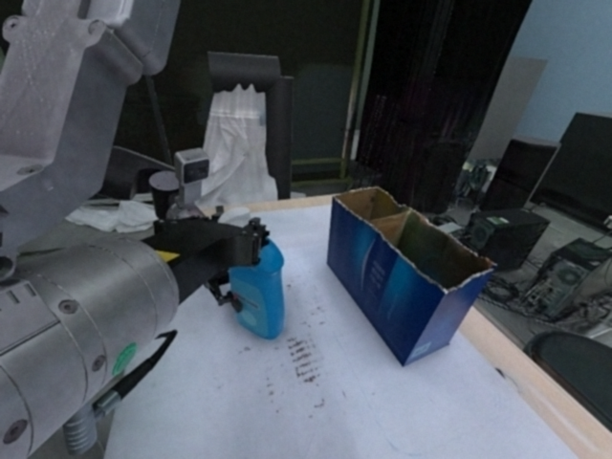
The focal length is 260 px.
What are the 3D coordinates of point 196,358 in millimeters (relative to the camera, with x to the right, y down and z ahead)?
(-157, 185, 373)

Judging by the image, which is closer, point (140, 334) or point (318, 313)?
point (140, 334)

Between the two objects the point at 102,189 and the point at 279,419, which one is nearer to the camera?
the point at 279,419

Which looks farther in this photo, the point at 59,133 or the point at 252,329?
the point at 252,329

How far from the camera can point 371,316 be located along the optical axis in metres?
0.431

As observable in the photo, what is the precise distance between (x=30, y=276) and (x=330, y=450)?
33.4 cm

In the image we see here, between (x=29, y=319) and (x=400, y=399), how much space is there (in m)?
0.390

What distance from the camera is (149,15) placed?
98 mm

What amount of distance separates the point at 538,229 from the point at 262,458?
1820 millimetres

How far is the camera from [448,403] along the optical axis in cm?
34.1

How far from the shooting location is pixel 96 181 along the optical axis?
0.093 m

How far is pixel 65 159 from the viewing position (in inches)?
3.22

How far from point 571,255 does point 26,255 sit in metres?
2.851

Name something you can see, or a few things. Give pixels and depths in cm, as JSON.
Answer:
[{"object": "open blue cardboard box", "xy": [425, 276], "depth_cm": 30.5}, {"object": "computer", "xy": [512, 237], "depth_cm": 144.9}]

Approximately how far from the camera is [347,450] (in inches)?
11.53

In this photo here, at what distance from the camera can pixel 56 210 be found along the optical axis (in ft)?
0.267

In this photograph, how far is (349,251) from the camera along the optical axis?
0.457 m

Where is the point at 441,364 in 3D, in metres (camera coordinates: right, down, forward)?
(0.201, 0.201, 0.385)
